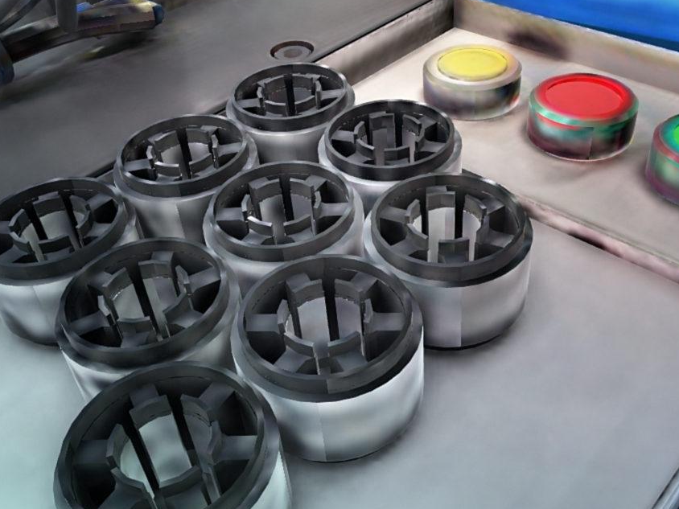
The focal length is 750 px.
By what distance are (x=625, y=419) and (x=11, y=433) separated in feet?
0.396

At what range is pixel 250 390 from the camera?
0.124m

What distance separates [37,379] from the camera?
0.533 feet

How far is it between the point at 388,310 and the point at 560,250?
5.5 cm

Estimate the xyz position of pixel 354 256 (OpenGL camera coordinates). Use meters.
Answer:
(0.003, 0.000, -0.148)

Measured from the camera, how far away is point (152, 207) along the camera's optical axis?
0.175 meters

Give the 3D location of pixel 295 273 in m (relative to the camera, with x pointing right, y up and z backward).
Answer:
(-0.009, -0.004, -0.149)

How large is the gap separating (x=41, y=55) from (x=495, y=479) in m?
0.206

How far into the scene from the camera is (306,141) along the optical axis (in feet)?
0.634

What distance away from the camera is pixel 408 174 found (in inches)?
6.76

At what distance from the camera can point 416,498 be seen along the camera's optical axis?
134 mm

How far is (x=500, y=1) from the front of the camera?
260 mm

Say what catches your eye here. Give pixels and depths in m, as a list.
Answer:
- stator core (115, 430): 0.120 m
- red button (564, 100): 0.207 m

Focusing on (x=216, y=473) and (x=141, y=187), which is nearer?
(x=216, y=473)

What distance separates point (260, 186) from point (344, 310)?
0.129 ft

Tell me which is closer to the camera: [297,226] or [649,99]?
[297,226]

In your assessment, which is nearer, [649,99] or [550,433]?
[550,433]

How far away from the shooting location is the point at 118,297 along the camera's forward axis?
0.495 ft
